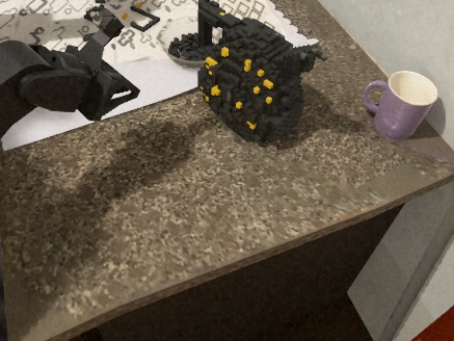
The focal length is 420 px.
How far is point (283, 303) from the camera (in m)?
1.107
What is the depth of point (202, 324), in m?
0.963
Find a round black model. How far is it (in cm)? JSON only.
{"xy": [272, 90], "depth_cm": 68.0}
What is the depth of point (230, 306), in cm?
95.0
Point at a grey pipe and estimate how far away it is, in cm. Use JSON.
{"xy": [442, 237], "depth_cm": 85.0}
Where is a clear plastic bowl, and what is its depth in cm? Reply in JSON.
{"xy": [167, 33], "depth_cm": 88.5}
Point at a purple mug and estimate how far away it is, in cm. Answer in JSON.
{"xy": [411, 106], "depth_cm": 73.2}
